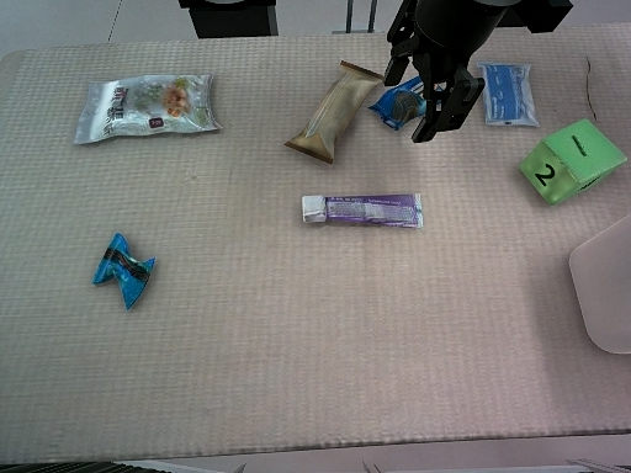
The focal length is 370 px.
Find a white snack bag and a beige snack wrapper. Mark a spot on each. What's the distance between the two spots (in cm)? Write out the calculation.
White snack bag: at (141, 96), depth ≈ 54.9 cm
Beige snack wrapper: at (337, 111), depth ≈ 52.4 cm
Offset across the image ≈ 29.0 cm
Depth offset = 54.9 − 52.4 = 2.5 cm
Distance = √(offset across the image² + depth offset²) = √(29.0² + 2.5²) = 29.1 cm
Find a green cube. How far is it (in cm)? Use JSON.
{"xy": [546, 166], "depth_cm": 47.6}
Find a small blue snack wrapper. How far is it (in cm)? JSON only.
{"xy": [126, 272], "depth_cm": 44.8}
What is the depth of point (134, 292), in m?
0.451
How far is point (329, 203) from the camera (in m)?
0.471
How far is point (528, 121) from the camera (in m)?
0.550
